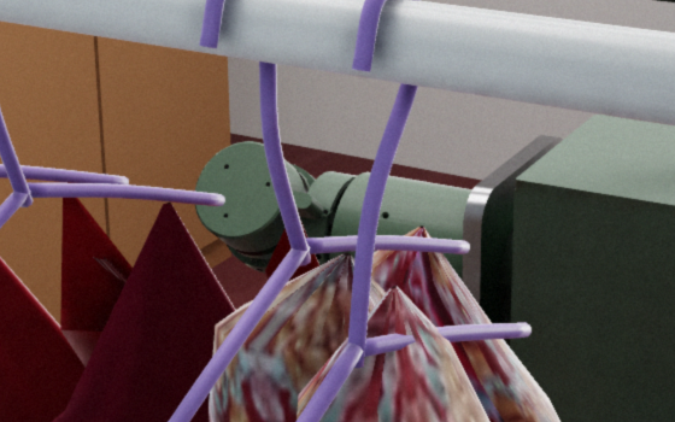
Operator: Is it pixel (604, 393) or pixel (29, 175) that's closer to the camera?
Robot: pixel (29, 175)
Operator: Is it pixel (219, 3) or pixel (494, 177) that's closer to the camera?
Robot: pixel (219, 3)
Operator: Please tell me the depth of pixel (500, 25) as seen from the camera. (in m) Roughly is fine. Number only.
Robot: 0.45
Operator: Give the 3D distance separating pixel (219, 3) and pixel (459, 59). (in m) Roughly is fine. Number only.
Robot: 0.07
Operator: I'm wondering how far pixel (494, 69) is from pixel (494, 177). (in m) Roughly is fine. Number only.
Robot: 0.89
Operator: How far off is pixel (500, 25) from pixel (604, 393) in m? Roughly is fine. Number only.
Robot: 0.89
Operator: Is pixel (494, 69) less than 0.82 m away from where the picture was taken?
Robot: yes
Operator: How far into the scene is pixel (459, 59), counting from the camera in m? Roughly is fine. Number only.
Robot: 0.45
